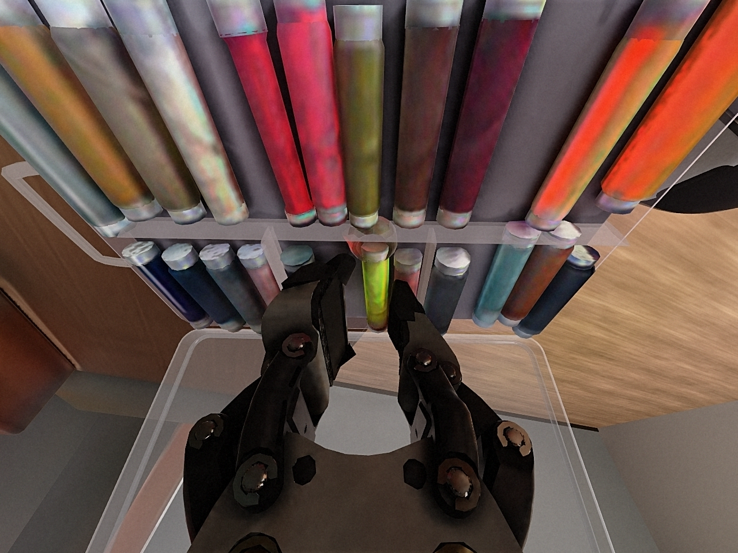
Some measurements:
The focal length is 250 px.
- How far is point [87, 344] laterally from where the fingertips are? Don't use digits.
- Three hundred seven millimetres left
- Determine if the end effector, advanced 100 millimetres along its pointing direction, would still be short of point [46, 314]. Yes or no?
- No
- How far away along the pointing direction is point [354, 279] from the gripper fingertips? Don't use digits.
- Six millimetres
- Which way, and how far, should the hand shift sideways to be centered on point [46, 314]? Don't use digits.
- Two hundred ninety-nine millimetres left
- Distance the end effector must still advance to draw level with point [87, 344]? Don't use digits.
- Fifty-three millimetres
